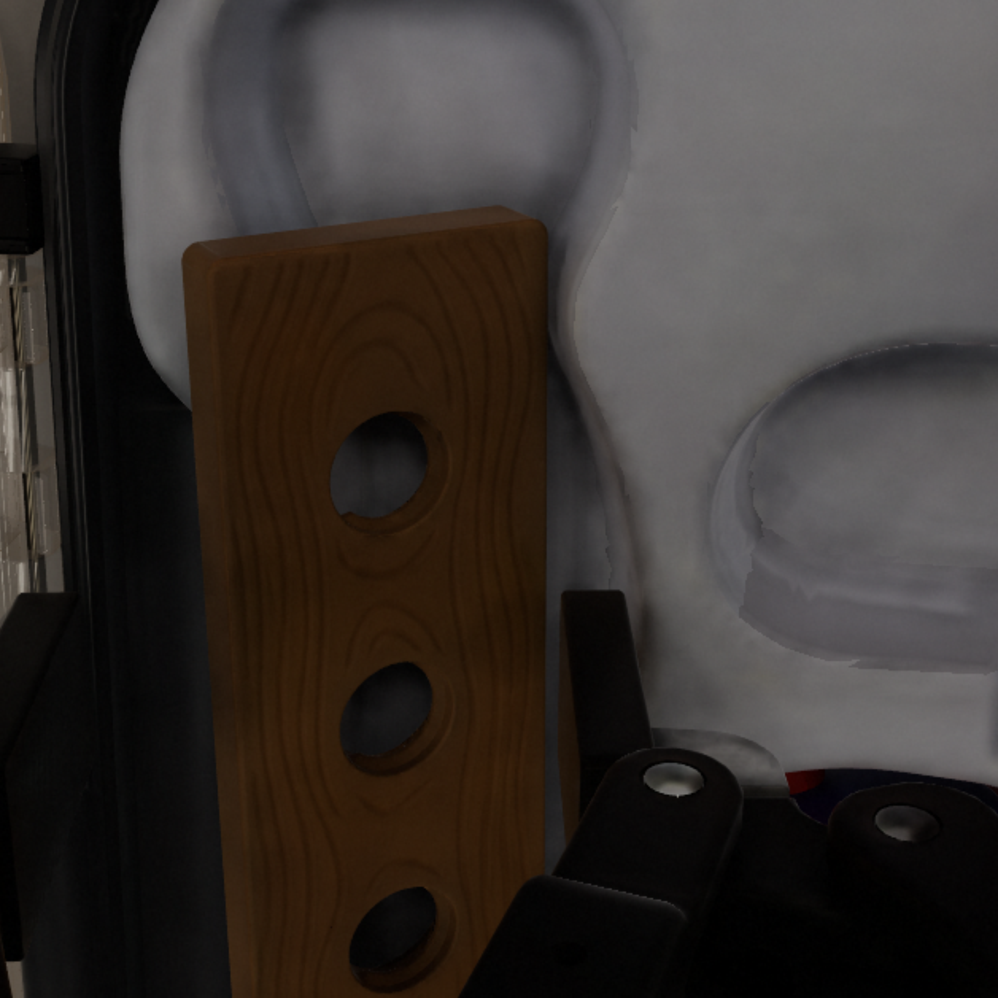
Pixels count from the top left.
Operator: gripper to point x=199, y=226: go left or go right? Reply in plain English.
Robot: Hmm, left.
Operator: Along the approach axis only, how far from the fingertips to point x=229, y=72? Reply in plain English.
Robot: It's 1.1 cm.
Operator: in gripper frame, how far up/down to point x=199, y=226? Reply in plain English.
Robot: The gripper should go 4.9 cm up.
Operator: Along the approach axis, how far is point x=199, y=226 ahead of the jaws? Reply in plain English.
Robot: About 0.6 cm.
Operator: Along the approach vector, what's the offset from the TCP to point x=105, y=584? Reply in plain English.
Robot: Looks like 1.7 cm.
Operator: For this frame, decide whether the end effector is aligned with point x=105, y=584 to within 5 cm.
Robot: yep
